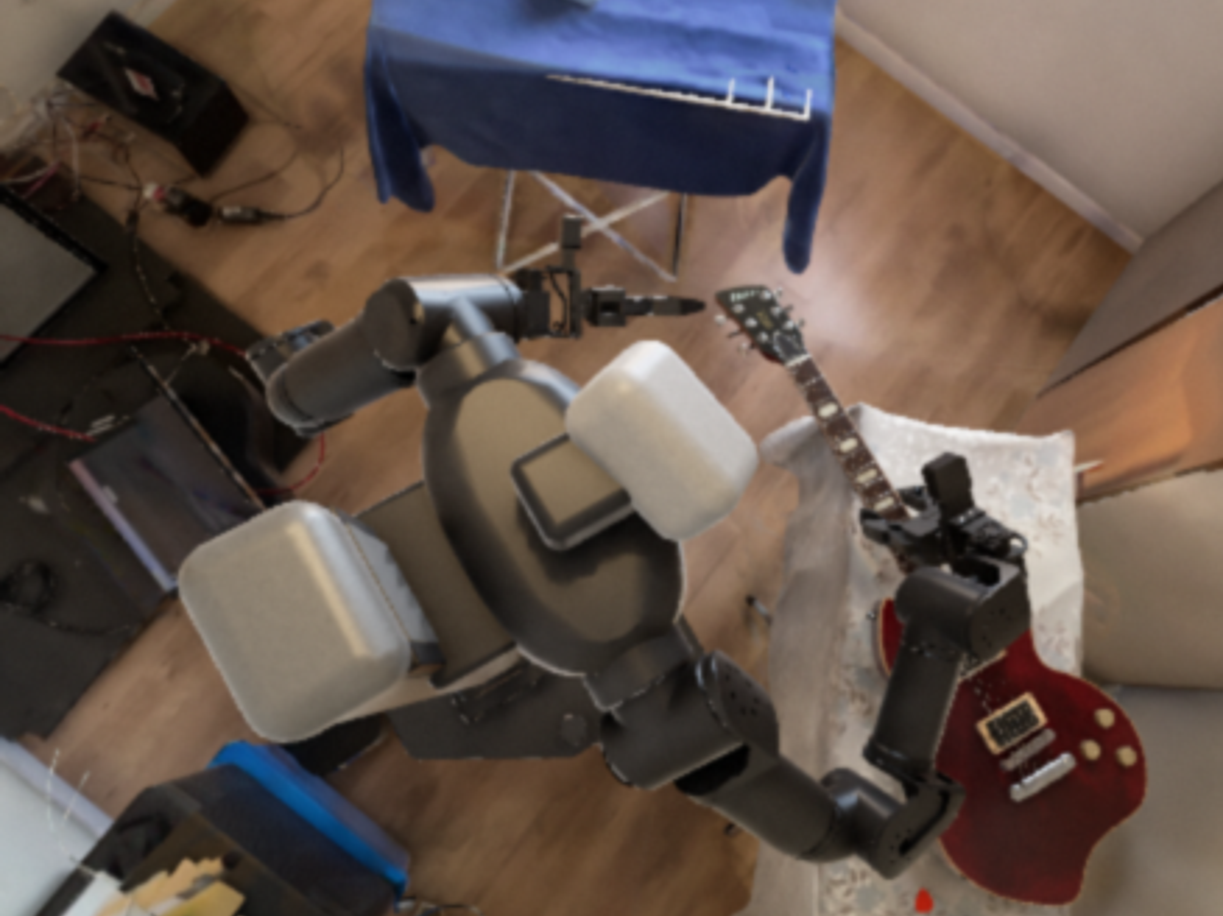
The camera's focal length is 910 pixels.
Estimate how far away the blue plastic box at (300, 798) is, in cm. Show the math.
Physical size ≈ 44.6 cm
Edges: (226, 744), (410, 878)
Apparent size = √((410 - 226)² + (878 - 744)²) = 228 px
Distance = focal length × physical size / apparent size = 910 × 44.6 / 228 = 178.0 cm
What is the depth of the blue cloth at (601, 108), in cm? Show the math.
Physical size ≈ 79.8 cm
Edges: (366, 99), (831, 117)
Apparent size = √((831 - 366)² + (117 - 99)²) = 465 px
Distance = focal length × physical size / apparent size = 910 × 79.8 / 465 = 156.2 cm
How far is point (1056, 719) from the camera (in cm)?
125.2
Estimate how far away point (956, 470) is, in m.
1.06
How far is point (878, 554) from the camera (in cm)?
132.0
